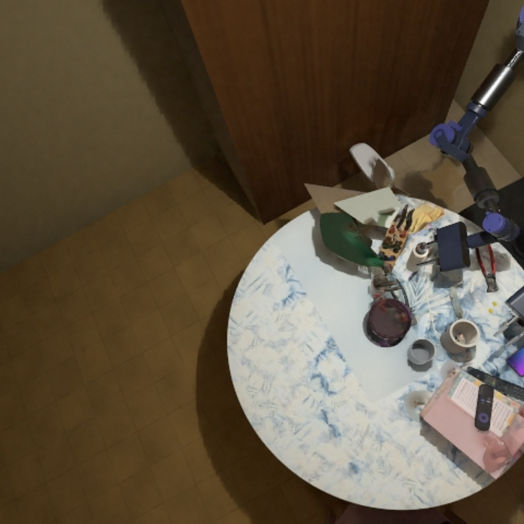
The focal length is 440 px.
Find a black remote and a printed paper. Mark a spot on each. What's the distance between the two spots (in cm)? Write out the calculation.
Black remote: pixel (484, 419), depth: about 137.0 cm
Printed paper: pixel (467, 383), depth: about 142.7 cm
Difference across the image: about 9.9 cm
Depth difference = 142.7 - 137.0 = 5.7 cm
Straight-line distance = sqrt(difference across the image^2 + depth difference^2) = sqrt(9.9^2 + 5.7^2) = 11.4 cm
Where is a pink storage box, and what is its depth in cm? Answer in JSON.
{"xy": [465, 432], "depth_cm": 138.4}
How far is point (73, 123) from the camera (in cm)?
219.8
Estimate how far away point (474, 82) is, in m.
2.482
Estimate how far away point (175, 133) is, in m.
2.585
